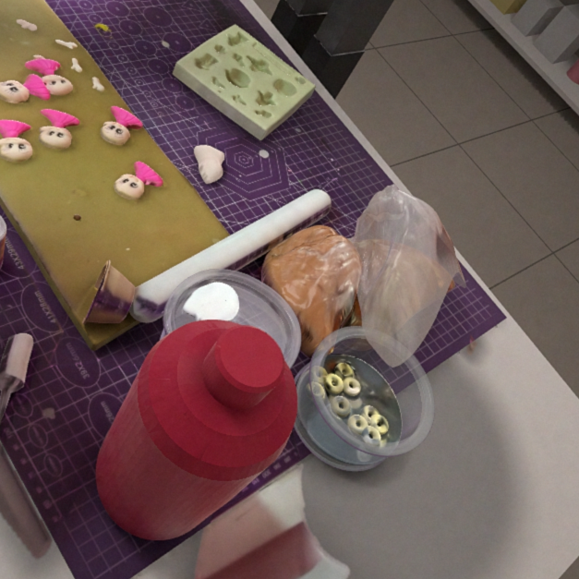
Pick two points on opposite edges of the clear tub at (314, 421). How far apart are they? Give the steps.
Real size ≈ 9.3 cm
Edges: (307, 364), (419, 445)
Size in the image = √((419 − 307)² + (445 − 364)²) = 138 px
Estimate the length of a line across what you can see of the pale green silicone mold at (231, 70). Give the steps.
Real size ≈ 11.5 cm
Edges: (199, 45), (289, 115)
Size in the image = √((289 − 199)² + (115 − 45)²) = 114 px
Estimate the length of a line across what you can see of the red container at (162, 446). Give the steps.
Real size ≈ 7.5 cm
Edges: (131, 386), (250, 482)
Size in the image = √((250 − 131)² + (482 − 386)²) = 153 px
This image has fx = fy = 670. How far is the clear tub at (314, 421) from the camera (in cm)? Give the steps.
Distance = focal length × real size ÷ size in the image = 670 × 9.3 ÷ 138 = 45.2 cm
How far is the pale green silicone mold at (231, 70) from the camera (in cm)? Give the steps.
Distance = focal length × real size ÷ size in the image = 670 × 11.5 ÷ 114 = 67.6 cm
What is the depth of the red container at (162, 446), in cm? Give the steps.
Distance = focal length × real size ÷ size in the image = 670 × 7.5 ÷ 153 = 32.8 cm
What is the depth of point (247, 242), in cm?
52.6
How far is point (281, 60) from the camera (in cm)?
70.3
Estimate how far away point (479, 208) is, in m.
1.991
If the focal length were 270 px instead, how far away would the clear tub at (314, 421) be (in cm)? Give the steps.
Distance = focal length × real size ÷ size in the image = 270 × 9.3 ÷ 138 = 18.2 cm
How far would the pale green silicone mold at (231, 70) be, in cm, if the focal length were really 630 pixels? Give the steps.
Distance = focal length × real size ÷ size in the image = 630 × 11.5 ÷ 114 = 63.6 cm
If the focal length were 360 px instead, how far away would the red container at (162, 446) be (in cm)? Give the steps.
Distance = focal length × real size ÷ size in the image = 360 × 7.5 ÷ 153 = 17.6 cm
